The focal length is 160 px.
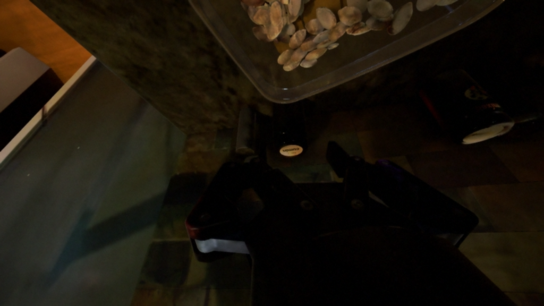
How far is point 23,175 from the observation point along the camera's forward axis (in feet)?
1.284

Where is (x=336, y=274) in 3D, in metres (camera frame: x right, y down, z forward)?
(0.015, 0.027, 0.036)

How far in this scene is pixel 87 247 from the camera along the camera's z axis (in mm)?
263

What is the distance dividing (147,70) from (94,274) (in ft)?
1.026

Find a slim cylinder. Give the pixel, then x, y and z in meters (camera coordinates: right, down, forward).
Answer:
(246, 136), at (-0.038, -0.024, 0.232)

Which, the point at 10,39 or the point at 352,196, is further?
the point at 10,39

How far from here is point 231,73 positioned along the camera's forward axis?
20.8cm

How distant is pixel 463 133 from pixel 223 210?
27.2 centimetres

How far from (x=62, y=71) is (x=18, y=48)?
0.186m

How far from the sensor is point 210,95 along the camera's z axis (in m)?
0.239

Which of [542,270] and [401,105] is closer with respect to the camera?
[542,270]

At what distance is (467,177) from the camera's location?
0.190 meters

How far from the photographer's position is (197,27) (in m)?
0.163

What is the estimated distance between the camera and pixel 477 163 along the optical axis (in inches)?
7.71

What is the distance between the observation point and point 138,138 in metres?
0.372

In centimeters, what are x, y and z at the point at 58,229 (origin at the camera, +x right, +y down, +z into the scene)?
(-39.7, 14.2, 29.2)

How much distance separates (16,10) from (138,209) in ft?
5.067

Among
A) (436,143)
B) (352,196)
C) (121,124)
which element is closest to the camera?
(352,196)
